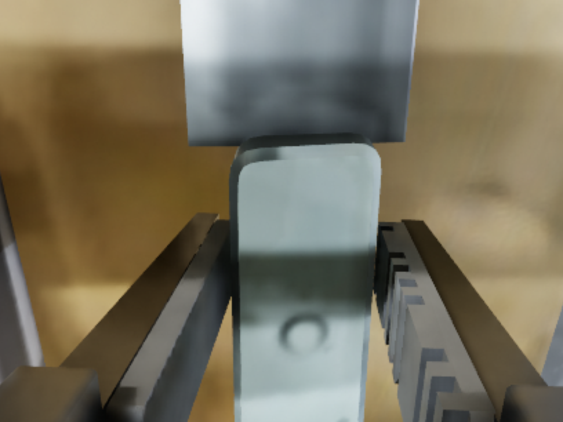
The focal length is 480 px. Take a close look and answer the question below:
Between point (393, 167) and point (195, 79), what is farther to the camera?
point (393, 167)

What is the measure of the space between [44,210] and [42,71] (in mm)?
27

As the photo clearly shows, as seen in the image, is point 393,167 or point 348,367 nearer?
point 348,367

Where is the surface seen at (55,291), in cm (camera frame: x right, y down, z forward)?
(-4.8, 1.7, 10.5)

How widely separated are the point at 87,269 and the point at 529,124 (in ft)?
0.308

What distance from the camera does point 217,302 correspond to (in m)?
0.064

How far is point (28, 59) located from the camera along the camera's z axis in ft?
0.270

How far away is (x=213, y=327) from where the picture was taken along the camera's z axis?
6.2 cm

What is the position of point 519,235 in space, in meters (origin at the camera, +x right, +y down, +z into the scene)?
(0.052, 0.005, 0.103)

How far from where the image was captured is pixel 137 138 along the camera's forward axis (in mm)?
89

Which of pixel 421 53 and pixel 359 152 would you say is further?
pixel 421 53

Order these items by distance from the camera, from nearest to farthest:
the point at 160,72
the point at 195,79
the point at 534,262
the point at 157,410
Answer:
the point at 157,410, the point at 195,79, the point at 160,72, the point at 534,262

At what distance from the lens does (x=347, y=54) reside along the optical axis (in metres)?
0.061

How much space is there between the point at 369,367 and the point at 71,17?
0.100 m

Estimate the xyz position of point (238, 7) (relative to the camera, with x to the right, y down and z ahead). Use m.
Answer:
(-0.005, -0.024, 0.058)

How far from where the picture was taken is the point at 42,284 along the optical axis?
4.10 inches

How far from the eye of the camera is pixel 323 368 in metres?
0.073

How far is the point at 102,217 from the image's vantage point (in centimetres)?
9.7

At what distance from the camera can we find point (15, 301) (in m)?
0.096

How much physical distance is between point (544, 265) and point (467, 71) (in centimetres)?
5.0

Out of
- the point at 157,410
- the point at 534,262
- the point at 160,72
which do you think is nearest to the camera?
the point at 157,410

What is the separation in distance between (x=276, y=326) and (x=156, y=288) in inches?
0.81
